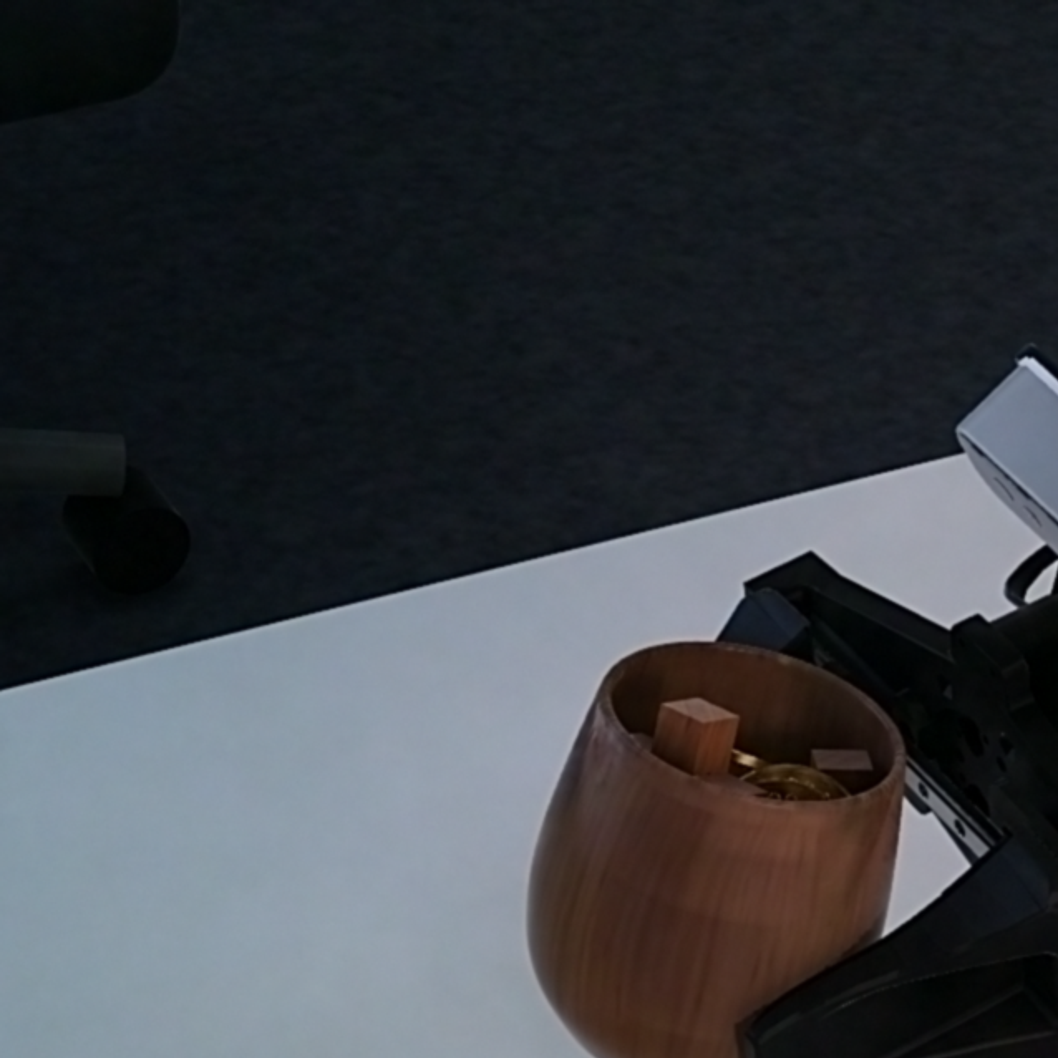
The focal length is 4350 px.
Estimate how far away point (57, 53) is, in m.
2.15
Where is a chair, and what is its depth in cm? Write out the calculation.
Location: (97, 509)
Edges: (25, 429), (179, 571)
Size in pixels = √((179 - 25)² + (571 - 429)²) = 209 px
Actual size ≈ 12.3 cm
Depth = focal length · actual size / size in pixels = 4350 · 12.3 / 209 = 256.0 cm
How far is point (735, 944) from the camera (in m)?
0.89
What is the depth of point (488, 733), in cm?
126.4
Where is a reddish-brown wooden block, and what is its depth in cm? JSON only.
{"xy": [684, 725], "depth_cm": 89.4}
